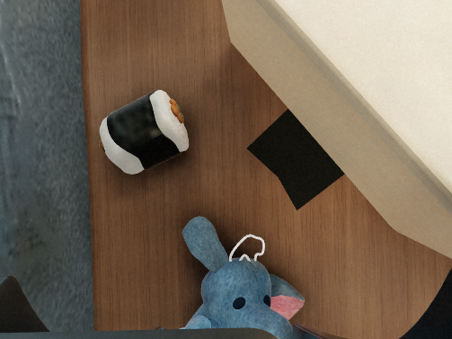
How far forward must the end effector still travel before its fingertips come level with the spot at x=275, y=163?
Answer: 49 mm
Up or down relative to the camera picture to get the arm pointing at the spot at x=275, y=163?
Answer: Up
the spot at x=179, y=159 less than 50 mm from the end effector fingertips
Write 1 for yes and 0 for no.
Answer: 0
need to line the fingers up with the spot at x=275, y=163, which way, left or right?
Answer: Right
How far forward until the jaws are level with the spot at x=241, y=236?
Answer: 37 mm
